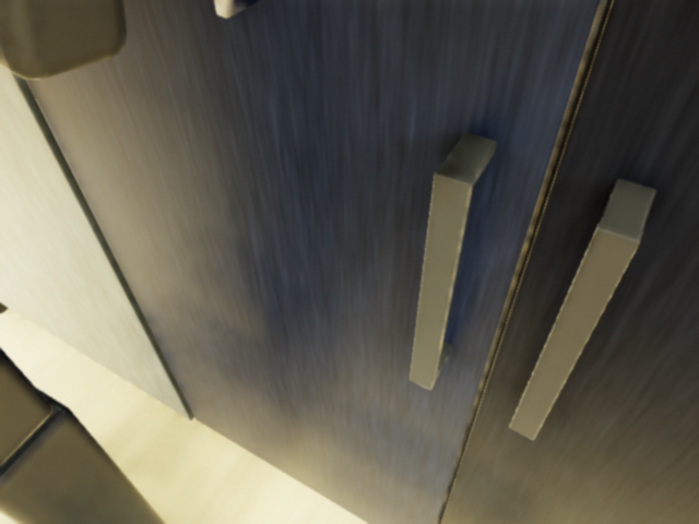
The spot at <211, 144> and the spot at <459, 411>: which one is nearer to the camera?
The spot at <211, 144>
How much distance separates the camera from the spot at <614, 66>?
153 millimeters
How far is the spot at <178, 170> from me, looking through this camera?
306 millimeters
Which is the more faraway one, the spot at <93, 508> or the spot at <2, 258>?
The spot at <2, 258>
Quick one: depth of the spot at <642, 328>?
211 millimeters
